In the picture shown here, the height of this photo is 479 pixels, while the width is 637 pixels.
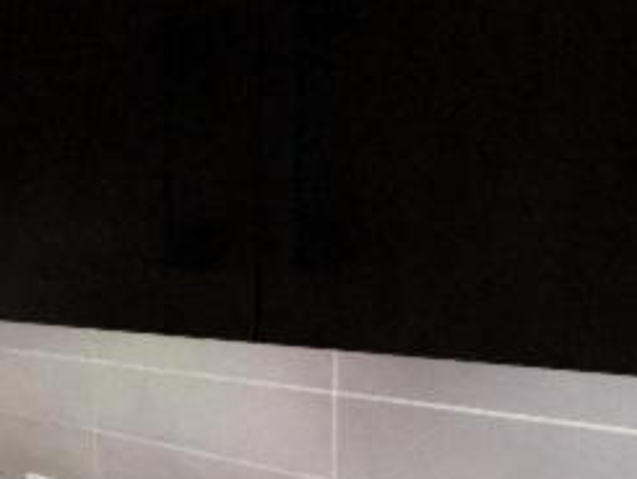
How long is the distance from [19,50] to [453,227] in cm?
40.9

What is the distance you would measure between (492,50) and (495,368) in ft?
1.365

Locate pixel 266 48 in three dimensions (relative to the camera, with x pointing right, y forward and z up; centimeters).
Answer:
(-3.1, 45.5, 11.4)

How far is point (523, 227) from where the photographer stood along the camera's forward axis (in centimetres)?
35.6

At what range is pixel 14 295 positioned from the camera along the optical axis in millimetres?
605

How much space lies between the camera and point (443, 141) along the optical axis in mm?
384

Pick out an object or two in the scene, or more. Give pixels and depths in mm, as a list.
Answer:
- black wall cabinet (120, 173): 531 mm

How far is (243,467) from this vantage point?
89.8cm

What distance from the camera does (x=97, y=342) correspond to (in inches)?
42.10

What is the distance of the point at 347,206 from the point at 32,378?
91.4cm

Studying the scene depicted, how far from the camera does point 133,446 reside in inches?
40.06

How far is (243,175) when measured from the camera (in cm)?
46.3

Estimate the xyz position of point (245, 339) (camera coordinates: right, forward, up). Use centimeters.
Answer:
(-4.6, 45.8, -6.3)

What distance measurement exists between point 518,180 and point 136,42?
11.70 inches

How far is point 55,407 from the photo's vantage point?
112.4 cm
